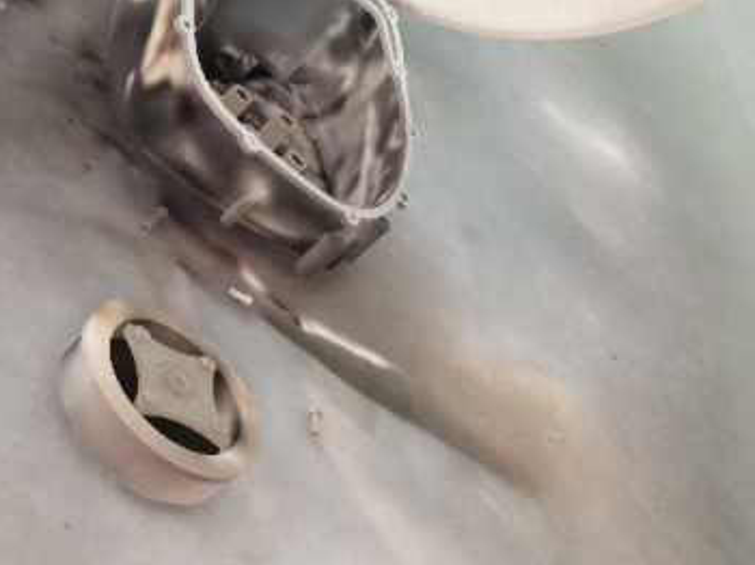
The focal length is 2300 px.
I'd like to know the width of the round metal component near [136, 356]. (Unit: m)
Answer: approximately 0.12 m
